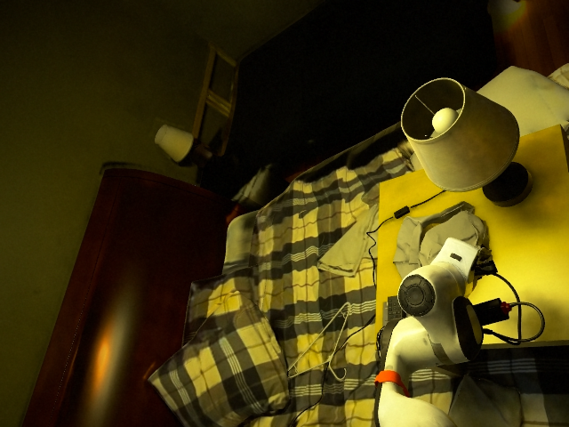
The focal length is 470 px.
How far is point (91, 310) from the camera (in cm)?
239.8
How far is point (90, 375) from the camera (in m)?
2.25
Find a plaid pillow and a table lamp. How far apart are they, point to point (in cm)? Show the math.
Plaid pillow: at (192, 384), depth ≈ 211.7 cm
Table lamp: at (468, 164), depth ≈ 99.5 cm
Difference in the image plane ≈ 118.2 cm
Depth difference = 211.7 − 99.5 = 112.2 cm
Straight-line distance = √(difference in the image plane² + depth difference²) = √(118.2² + 112.2²) = 163.0 cm
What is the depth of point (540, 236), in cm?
113.9
